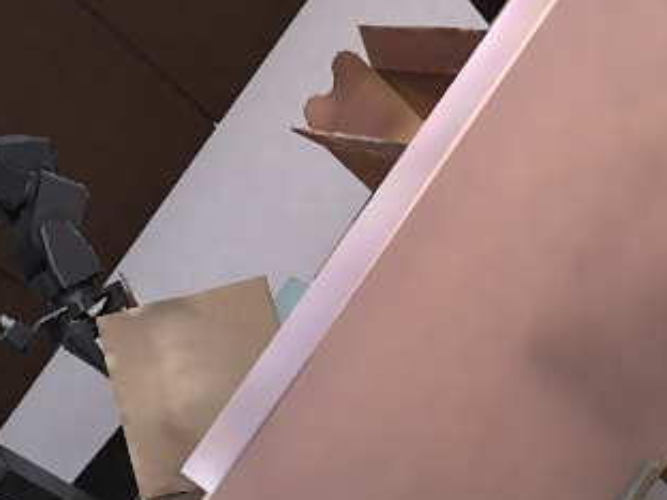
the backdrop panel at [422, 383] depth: 3 feet
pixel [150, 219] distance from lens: 10 feet
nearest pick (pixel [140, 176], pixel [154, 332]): pixel [154, 332]
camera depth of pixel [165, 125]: 10 feet
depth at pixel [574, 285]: 3 feet
